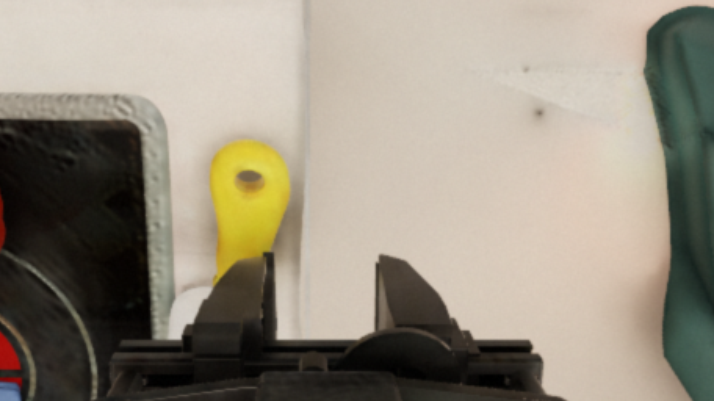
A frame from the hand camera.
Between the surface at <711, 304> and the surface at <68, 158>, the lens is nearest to the surface at <68, 158>.
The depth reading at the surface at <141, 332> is 8.9 in.
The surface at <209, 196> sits 8.6 in from the camera.
